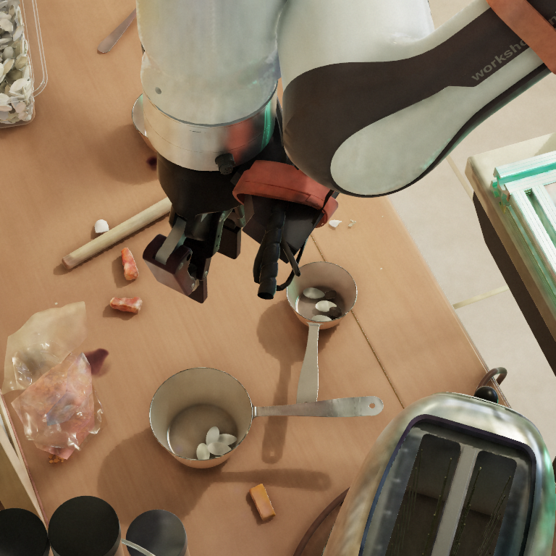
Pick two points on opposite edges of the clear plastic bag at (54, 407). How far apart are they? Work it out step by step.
Real size ≈ 12.5 cm
Edges: (36, 312), (64, 459)
Apparent size = √((64 - 36)² + (459 - 312)²) = 150 px
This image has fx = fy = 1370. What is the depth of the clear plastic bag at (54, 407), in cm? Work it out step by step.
Distance = focal length × real size / apparent size = 1370 × 12.5 / 150 = 114.2 cm
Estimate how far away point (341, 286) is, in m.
1.204
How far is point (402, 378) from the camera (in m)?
1.167
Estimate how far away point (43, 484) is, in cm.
111.1
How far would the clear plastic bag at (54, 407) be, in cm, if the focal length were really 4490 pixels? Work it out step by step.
Distance = focal length × real size / apparent size = 4490 × 12.5 / 150 = 374.2 cm
